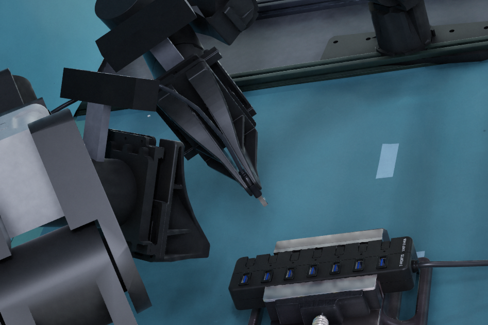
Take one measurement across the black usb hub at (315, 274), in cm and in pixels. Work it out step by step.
Physical size ≈ 16.9 cm
Endpoints: (228, 285), (418, 262)
Size in the image = √((418 - 228)² + (285 - 262)²) = 191 px
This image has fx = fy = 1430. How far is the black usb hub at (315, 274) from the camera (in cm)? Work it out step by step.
Distance = focal length · physical size / size in the image = 1430 · 16.9 / 191 = 126.5 cm
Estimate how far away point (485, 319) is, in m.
1.222
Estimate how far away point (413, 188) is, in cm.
140.8
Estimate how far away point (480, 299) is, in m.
1.246
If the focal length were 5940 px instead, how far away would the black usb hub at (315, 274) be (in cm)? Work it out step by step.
Distance = focal length · physical size / size in the image = 5940 · 16.9 / 191 = 525.6 cm
